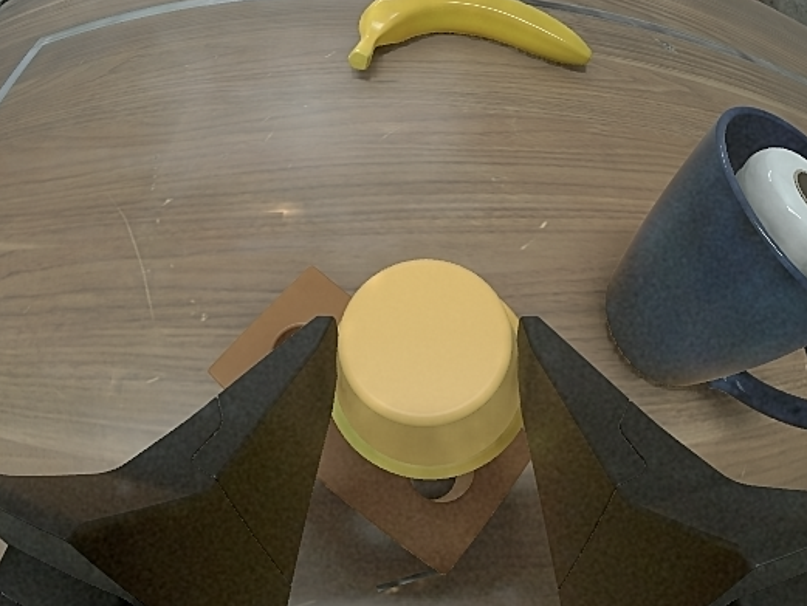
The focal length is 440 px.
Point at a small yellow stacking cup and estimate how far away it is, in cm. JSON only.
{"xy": [411, 335], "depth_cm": 8.4}
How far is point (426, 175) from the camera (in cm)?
22.3
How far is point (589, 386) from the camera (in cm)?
6.8
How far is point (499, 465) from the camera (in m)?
0.128
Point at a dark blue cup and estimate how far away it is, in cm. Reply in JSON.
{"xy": [696, 324], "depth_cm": 13.3}
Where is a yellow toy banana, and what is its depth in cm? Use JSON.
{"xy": [428, 10], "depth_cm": 25.9}
